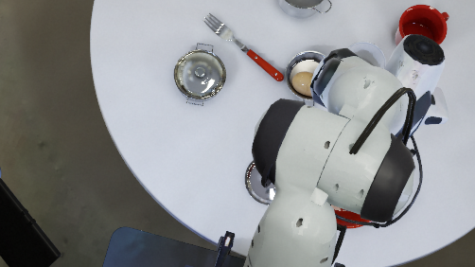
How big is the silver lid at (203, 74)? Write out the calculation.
Physical size ≈ 9.4 cm
Endpoints: (175, 74), (224, 74)
Size in pixels = 224 - 175 = 49 px
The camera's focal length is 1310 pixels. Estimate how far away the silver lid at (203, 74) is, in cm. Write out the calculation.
Depth = focal length · physical size / size in pixels = 1310 · 9.4 / 49 = 251.3 cm
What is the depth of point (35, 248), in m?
1.846
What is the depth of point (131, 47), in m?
2.536
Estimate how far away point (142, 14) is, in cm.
255.9
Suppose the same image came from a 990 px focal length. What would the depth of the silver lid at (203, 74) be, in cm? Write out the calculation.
Depth = focal length · physical size / size in pixels = 990 · 9.4 / 49 = 189.9 cm
